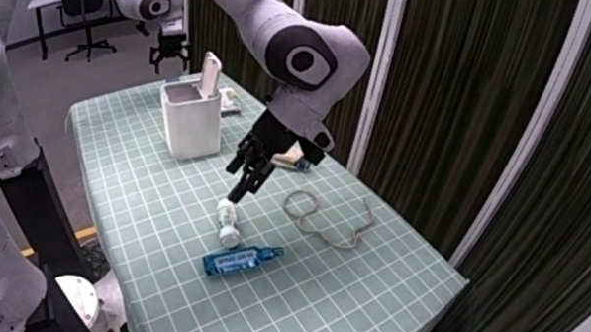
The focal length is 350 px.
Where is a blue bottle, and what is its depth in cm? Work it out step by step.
Position in the image: (239, 255)
Edges: (204, 266), (273, 252)
Span in the image = √((273 − 204)² + (266 − 252)²) = 70 px
Real span ≈ 13.3 cm
Depth = focal length × real span / span in the image = 350 × 13.3 / 70 = 66.5 cm
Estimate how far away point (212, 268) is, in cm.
61.8
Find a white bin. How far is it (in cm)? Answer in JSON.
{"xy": [187, 129], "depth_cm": 83.4}
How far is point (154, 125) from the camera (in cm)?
100.9
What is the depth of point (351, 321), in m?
0.61
